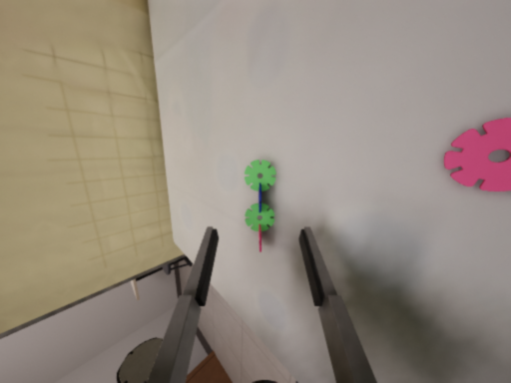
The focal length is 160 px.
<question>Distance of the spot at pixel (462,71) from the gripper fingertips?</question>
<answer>Around 140 mm.</answer>
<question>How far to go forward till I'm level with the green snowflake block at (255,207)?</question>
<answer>Around 48 mm.</answer>
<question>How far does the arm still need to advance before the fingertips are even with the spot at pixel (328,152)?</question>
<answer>Around 44 mm.</answer>
